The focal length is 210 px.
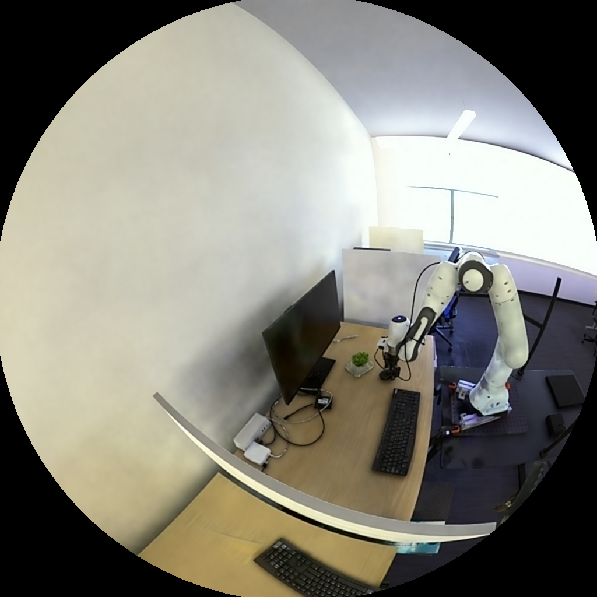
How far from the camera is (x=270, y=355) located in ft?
2.208

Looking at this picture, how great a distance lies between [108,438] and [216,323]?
0.528 metres

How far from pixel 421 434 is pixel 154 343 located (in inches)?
40.89

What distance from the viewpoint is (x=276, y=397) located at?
3.556ft

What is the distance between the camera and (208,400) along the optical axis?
658mm

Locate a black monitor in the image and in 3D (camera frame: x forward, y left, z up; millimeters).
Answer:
(304, 331), at (855, -25, -136)

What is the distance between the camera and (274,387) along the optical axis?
1.057m

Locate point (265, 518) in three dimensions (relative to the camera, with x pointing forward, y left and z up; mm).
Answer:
(431, 115, -766)

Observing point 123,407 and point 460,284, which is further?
point 460,284

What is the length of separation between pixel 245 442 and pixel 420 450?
0.714 m

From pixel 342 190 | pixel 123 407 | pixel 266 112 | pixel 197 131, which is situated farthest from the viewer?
pixel 342 190

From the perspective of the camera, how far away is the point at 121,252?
1.205 feet

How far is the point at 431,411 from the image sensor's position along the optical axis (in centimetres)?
73.3

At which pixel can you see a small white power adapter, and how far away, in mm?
(256,453), 666 mm

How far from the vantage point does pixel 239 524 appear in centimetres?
39.9

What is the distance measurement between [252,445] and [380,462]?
20.38 inches

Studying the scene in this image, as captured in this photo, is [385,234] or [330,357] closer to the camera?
[330,357]

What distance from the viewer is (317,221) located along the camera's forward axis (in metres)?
1.291

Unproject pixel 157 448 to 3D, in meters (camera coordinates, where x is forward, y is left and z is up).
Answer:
(0.447, 0.459, -0.489)

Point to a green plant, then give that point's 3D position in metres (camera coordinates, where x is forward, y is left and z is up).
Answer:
[362,362], at (1.022, -0.336, -0.332)

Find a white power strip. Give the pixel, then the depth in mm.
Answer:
(253, 432), 740 mm

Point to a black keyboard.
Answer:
(395, 434)
